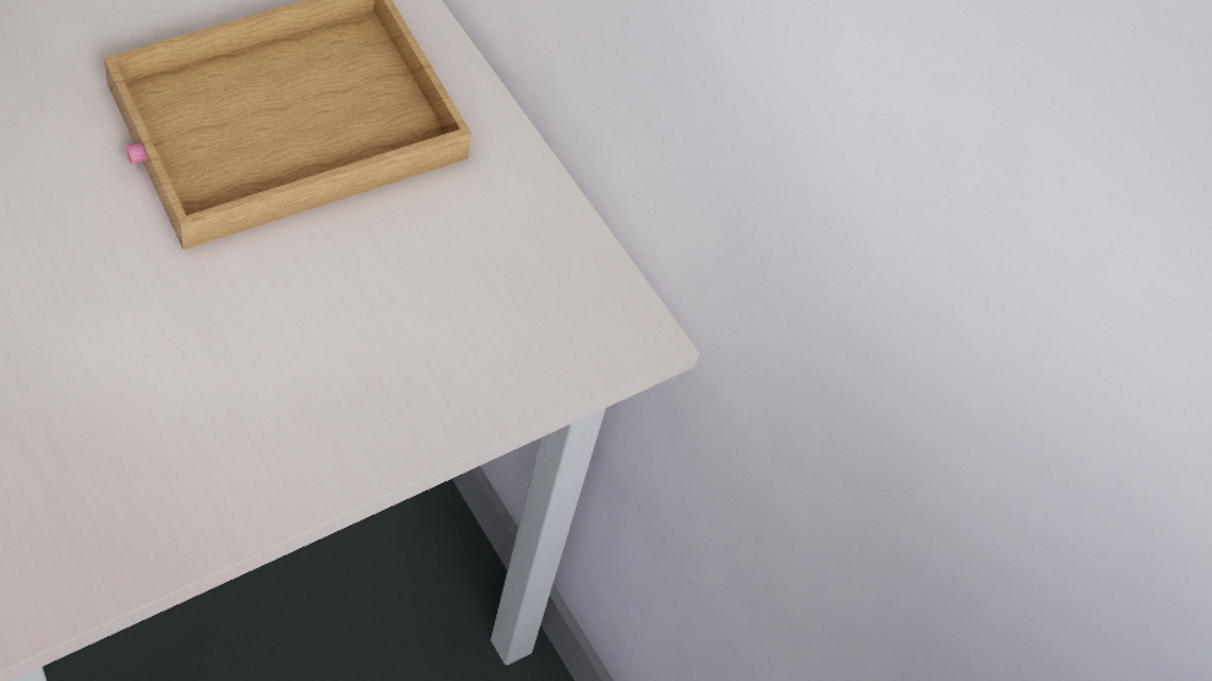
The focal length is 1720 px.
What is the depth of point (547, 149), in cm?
165.4
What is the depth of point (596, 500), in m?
1.885
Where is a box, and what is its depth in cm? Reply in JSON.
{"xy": [327, 123], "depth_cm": 165.6}
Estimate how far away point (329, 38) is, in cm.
172.0
